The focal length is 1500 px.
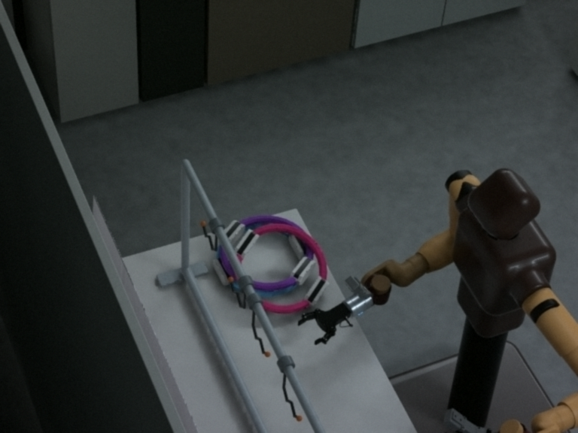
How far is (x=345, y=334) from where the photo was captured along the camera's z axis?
438.0cm

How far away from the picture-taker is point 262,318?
376.9 centimetres

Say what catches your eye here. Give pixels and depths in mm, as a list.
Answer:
- rack (215, 228): 3947 mm
- dark pink ring (317, 290): 4419 mm
- purple ring (302, 268): 4439 mm

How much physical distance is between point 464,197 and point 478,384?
26.18 inches

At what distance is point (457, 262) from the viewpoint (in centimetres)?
418.5

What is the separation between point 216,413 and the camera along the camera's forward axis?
4.182 meters

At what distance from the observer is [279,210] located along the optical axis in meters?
5.611

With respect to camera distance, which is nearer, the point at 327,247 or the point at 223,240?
the point at 223,240

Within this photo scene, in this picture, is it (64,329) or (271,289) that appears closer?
(64,329)

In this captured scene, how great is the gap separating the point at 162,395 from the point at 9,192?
1.438 metres

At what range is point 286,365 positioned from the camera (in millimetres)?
3674

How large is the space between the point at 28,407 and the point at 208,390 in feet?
3.329

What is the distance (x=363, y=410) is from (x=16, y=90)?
1435mm

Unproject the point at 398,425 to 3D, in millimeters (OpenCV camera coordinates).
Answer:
(305, 582, 4191)

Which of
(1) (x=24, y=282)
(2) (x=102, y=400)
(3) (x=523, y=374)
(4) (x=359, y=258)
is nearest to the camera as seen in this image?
(2) (x=102, y=400)

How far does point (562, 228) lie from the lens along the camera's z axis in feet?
18.481

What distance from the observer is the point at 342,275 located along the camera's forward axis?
17.823 feet

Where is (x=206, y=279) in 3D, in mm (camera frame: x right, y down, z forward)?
(-246, 187, 4480)
